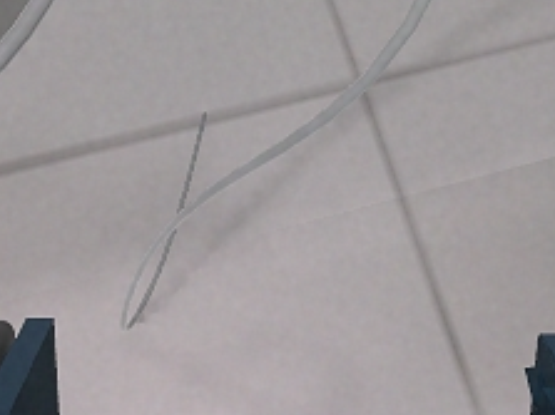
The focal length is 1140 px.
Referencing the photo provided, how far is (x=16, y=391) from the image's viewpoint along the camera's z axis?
0.071 metres

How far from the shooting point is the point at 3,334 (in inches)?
3.19

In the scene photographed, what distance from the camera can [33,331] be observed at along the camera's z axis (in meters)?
0.080

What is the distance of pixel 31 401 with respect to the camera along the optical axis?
74 millimetres
